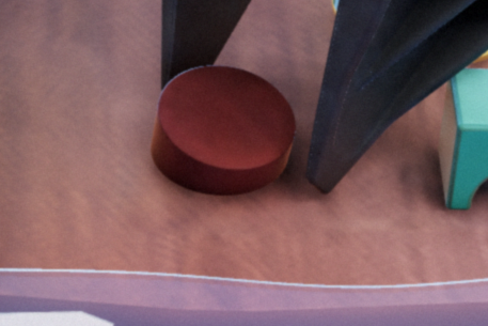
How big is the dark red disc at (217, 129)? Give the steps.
Physical size ≈ 4.0 cm
Edges: (155, 119), (292, 142)
Apparent size = sqrt((292 - 155)^2 + (142 - 119)^2) = 139 px
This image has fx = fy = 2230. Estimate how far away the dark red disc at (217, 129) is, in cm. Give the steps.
Depth = focal length * physical size / apparent size = 2230 * 4.0 / 139 = 64.2 cm
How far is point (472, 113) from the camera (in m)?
0.641
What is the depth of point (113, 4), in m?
0.718
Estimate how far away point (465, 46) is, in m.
0.648
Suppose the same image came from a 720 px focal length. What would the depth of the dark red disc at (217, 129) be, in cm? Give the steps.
Depth = focal length * physical size / apparent size = 720 * 4.0 / 139 = 20.7 cm
